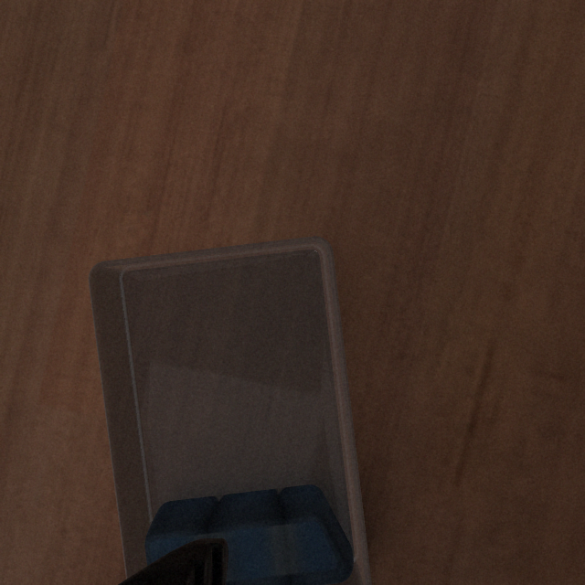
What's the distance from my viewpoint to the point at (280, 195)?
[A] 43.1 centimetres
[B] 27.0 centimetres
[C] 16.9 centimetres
C

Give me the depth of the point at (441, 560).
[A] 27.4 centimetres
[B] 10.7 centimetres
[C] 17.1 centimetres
C

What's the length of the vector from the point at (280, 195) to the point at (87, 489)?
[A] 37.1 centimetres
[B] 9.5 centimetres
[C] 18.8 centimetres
B

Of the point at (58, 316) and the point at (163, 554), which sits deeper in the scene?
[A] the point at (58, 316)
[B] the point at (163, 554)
A

